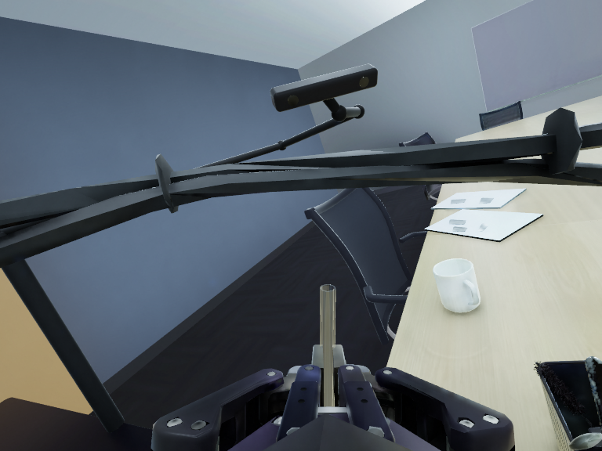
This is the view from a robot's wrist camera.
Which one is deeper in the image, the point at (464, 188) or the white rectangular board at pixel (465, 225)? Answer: The point at (464, 188).
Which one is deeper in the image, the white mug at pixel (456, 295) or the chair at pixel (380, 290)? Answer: The chair.
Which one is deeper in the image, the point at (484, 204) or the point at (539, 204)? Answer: The point at (484, 204).
